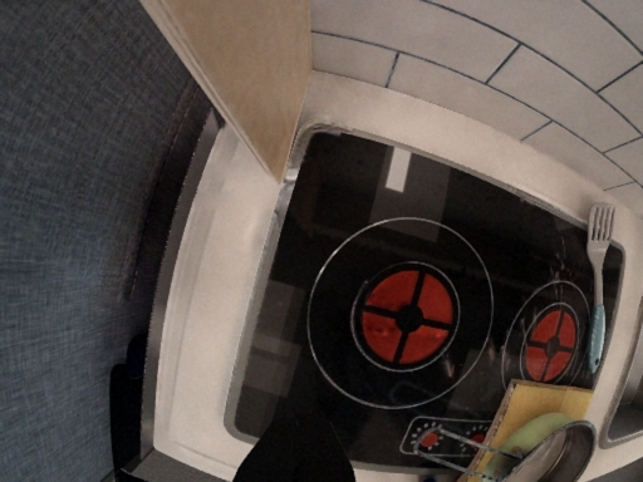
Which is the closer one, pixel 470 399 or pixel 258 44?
pixel 258 44

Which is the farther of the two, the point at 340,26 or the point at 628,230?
the point at 628,230

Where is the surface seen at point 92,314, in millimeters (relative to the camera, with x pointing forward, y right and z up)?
(168, -178, -57)

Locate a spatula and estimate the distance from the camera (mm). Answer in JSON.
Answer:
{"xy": [593, 251], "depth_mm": 141}

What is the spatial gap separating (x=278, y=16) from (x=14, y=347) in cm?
21.7

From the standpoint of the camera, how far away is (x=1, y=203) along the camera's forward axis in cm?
7.8

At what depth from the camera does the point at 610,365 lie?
14.1 centimetres

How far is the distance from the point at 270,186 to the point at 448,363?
0.463 feet

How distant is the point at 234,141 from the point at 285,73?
0.064m

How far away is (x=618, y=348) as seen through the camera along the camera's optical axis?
14.2cm

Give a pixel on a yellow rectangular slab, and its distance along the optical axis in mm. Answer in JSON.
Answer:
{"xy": [518, 398], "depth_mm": 132}

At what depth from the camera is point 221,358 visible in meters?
0.147

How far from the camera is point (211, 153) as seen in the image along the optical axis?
0.155 m

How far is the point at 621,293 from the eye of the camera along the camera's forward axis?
14.1cm

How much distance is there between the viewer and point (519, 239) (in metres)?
0.145

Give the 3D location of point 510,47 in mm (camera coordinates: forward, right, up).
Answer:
(87, 84, 86)

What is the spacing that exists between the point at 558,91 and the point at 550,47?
0.031 m

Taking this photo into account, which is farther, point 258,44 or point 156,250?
point 156,250

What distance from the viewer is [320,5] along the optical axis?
101 mm
